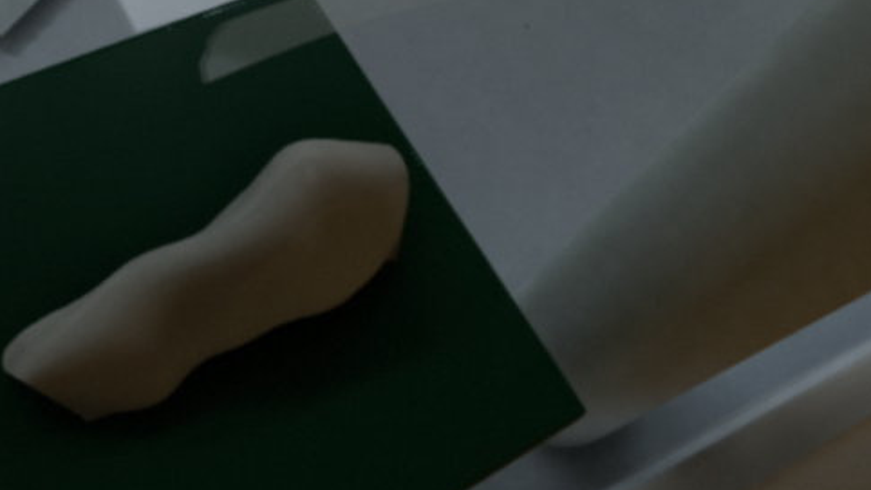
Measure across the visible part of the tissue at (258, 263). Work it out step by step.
Physical size ~ 7.3 cm
Edge pixels: (59, 403), (404, 161)
Apparent size = sqrt((404 - 59)**2 + (403 - 161)**2) = 421 px
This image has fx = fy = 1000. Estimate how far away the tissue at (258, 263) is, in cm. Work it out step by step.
Distance from the camera = focal length * physical size / apparent size = 1000 * 7.3 / 421 = 17.3 cm
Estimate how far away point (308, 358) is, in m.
0.188
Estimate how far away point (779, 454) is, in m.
0.288
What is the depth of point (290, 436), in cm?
18.2
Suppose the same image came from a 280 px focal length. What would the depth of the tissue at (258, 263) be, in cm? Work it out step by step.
Distance from the camera = focal length * physical size / apparent size = 280 * 7.3 / 421 = 4.9 cm
